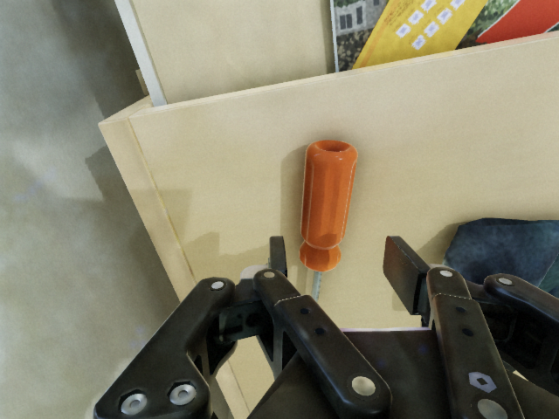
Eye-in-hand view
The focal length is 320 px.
Between the orange screwdriver at 319,250 and point 377,150, how far is it? Tell me briefly.
About 7.5 centimeters apart.
Could you check if the orange screwdriver at 319,250 is closer to the camera than 42 centimeters? Write 1 for yes and 0 for no.
1
Point 555,263 vs point 99,326: is the first one nearer the camera? Write 1 for yes and 0 for no.
1
